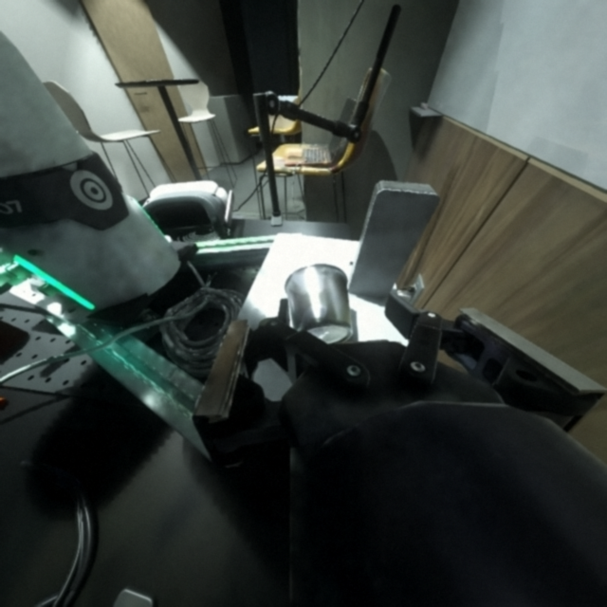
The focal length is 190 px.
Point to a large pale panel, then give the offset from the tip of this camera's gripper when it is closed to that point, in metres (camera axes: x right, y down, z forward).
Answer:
(467, 62), offset (0.482, -0.750, 0.408)

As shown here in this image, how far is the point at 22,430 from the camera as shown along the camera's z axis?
20.7 centimetres

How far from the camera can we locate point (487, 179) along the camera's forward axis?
1.381ft

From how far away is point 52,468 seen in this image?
0.597ft

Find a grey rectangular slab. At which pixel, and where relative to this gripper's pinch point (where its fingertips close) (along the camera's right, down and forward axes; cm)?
(377, 248), offset (4.9, -5.5, 2.4)

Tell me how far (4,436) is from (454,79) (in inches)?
52.58

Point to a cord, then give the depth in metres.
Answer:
(71, 481), 0.174 metres

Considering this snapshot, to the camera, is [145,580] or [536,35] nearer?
[145,580]

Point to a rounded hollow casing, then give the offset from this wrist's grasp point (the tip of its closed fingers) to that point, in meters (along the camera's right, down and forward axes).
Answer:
(203, 196), offset (-0.247, -0.229, 0.233)

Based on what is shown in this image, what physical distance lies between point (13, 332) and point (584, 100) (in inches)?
33.48

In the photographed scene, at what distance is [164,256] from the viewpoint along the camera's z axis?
0.269 metres

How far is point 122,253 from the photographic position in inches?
8.75

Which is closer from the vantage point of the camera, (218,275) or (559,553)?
(559,553)

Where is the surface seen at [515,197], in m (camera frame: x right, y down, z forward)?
(0.390, -0.194, 0.341)

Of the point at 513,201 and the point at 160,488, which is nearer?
the point at 160,488

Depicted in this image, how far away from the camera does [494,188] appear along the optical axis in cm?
39.5

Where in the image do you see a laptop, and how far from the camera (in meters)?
[327,153], 0.921 meters

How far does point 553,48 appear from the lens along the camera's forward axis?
1.011 ft

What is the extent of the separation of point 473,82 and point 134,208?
2.993 ft

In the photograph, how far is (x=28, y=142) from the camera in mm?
149

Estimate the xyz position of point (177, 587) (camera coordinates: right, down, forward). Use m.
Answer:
(-0.094, 0.213, 0.139)

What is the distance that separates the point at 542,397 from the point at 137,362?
31.9cm
